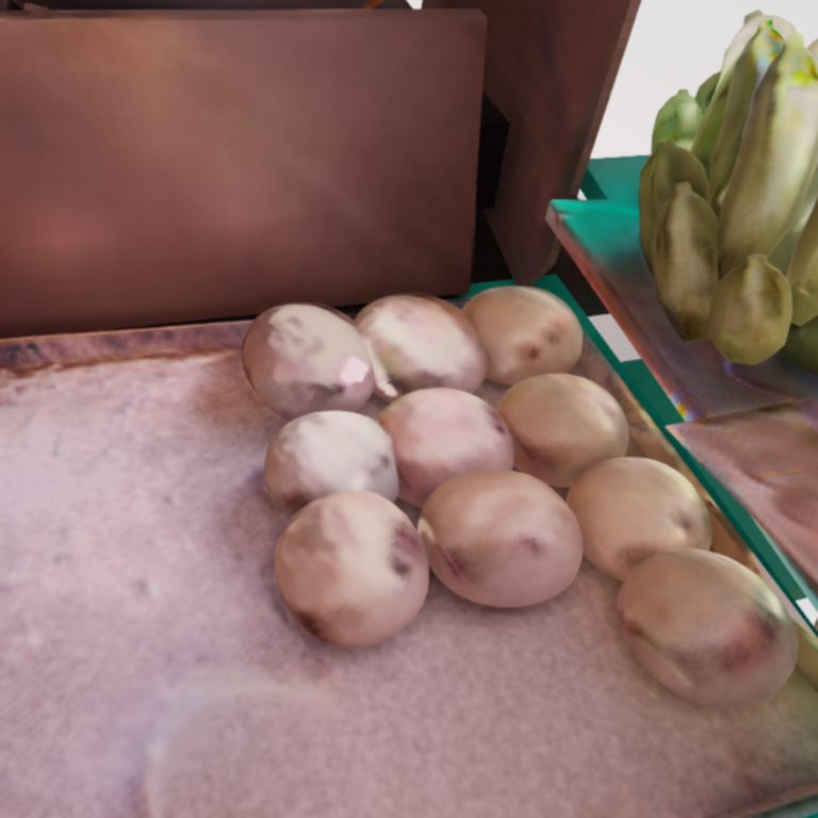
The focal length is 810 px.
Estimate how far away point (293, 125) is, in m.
0.490
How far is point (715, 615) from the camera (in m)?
0.349
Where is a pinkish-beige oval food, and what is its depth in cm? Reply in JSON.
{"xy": [471, 534], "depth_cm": 36.9}
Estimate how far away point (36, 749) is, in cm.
32.2
